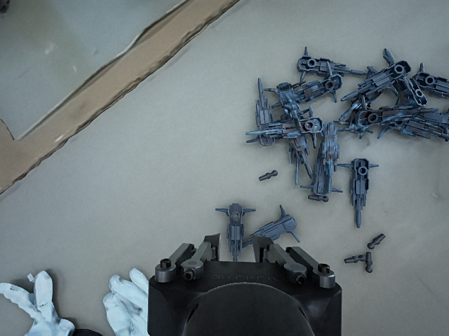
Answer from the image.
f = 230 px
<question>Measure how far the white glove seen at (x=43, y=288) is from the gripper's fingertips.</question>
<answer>Around 23.1 cm.</answer>
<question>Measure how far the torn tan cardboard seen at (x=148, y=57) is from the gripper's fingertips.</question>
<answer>Around 23.1 cm.</answer>
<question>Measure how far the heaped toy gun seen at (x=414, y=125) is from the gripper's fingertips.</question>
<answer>Around 22.6 cm.</answer>
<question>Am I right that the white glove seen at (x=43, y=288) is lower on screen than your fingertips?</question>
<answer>Yes.</answer>
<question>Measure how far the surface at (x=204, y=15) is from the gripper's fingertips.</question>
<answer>Around 25.7 cm.</answer>
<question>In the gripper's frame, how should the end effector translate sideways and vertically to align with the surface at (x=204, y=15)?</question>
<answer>Left by 3.7 cm, up by 25.1 cm.</answer>
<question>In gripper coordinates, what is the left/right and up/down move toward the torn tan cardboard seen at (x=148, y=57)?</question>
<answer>Left by 10.4 cm, up by 20.2 cm.</answer>
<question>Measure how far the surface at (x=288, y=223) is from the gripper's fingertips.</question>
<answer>Around 6.7 cm.</answer>
